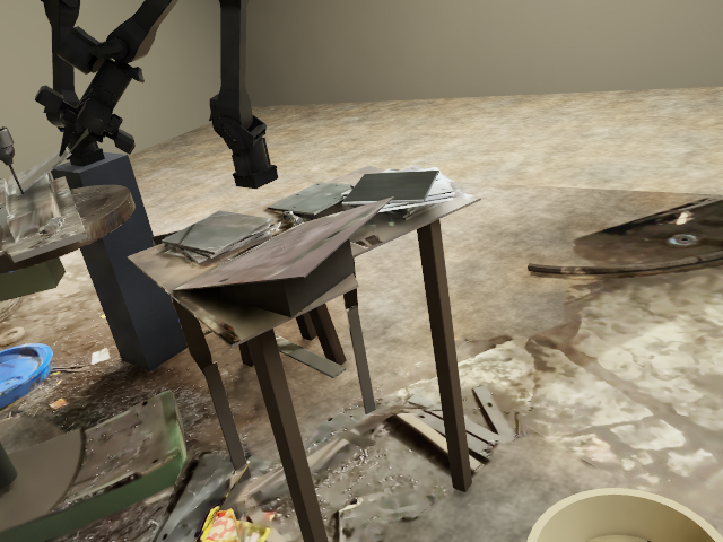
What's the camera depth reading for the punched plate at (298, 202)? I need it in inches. approximately 43.3 inches
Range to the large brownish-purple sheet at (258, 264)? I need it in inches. approximately 31.9 inches
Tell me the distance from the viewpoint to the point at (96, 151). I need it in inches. approximately 64.1 inches
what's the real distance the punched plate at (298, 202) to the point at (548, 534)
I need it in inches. approximately 25.4 inches
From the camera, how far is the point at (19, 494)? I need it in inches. approximately 54.6 inches
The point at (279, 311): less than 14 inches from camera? no
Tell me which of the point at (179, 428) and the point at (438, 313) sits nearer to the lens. the point at (438, 313)
